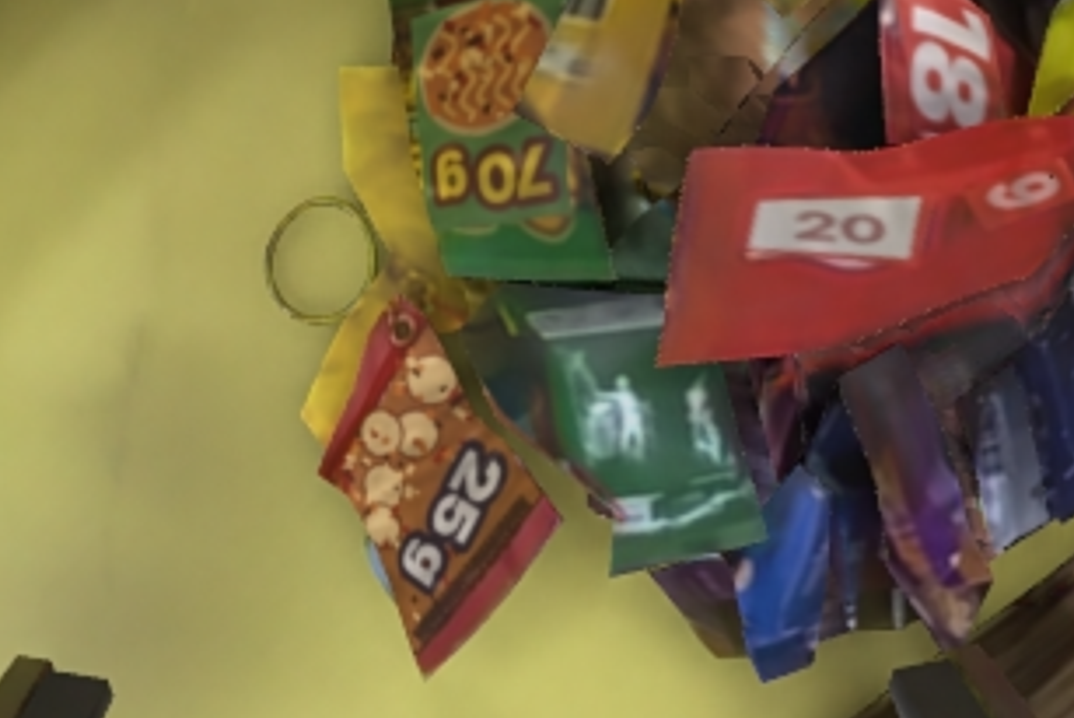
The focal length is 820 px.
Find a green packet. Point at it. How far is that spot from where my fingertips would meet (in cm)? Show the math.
Where the fingertips would meet: at (502, 671), depth: about 9.3 cm
Green packet: at (652, 481), depth: about 13.8 cm
Ahead = object depth - fingertip depth = 13.8 - 9.3 = 4.5 cm
Right of the fingertips: about 2.8 cm
Down from the fingertips: about -1.3 cm
Total distance = sqrt(ahead^2 + right^2 + down^2) = sqrt(4.5^2 + 2.8^2 + (-1.3)^2) = 5.5 cm
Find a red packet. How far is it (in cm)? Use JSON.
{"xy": [977, 197], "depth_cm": 10.4}
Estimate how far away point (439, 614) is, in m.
0.141
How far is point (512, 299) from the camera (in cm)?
15.1
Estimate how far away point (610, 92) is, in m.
0.103
